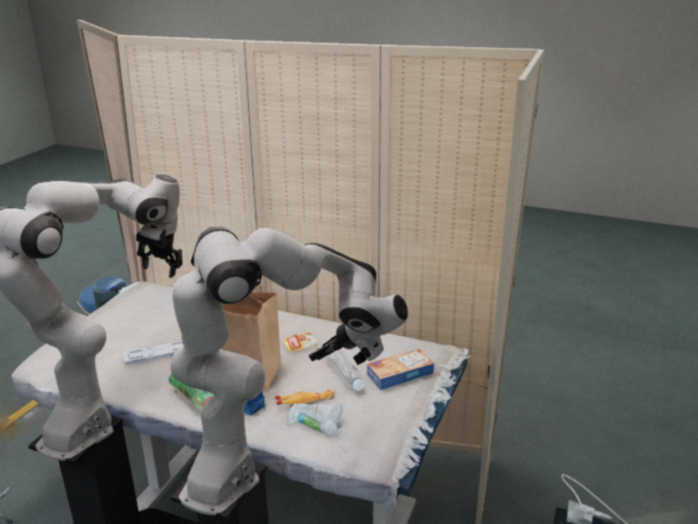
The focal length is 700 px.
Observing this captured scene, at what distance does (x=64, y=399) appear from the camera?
2.005 m

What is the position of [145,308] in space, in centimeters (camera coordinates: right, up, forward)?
(-79.1, -18.2, 273.7)

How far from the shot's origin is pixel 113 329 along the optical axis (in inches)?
102.36

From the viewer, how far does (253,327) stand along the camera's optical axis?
216.2cm

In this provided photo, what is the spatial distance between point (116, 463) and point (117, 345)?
486mm

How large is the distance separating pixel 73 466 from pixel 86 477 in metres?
0.053

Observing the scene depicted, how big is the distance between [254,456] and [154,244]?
2.309 feet

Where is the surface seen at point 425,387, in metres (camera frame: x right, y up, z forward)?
(0.248, -0.406, 2.268)

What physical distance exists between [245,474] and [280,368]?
54.8 cm

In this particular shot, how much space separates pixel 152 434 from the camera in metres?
2.176

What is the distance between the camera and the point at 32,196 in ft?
5.812

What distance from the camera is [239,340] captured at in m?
2.195

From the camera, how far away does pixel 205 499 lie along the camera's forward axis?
70.81 inches

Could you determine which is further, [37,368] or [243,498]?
[37,368]

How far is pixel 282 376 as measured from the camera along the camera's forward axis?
2331mm

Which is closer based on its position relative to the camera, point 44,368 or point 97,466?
point 97,466

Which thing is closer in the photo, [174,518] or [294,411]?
[294,411]
